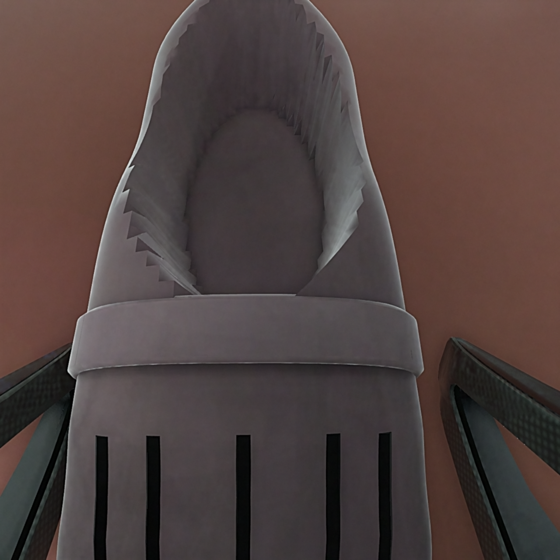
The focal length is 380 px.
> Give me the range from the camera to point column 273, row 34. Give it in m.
~0.114 m
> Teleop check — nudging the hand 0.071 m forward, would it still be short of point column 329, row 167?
no
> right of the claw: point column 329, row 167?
yes
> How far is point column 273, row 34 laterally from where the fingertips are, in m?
0.004 m to the right
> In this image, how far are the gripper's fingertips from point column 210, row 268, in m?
~0.032 m
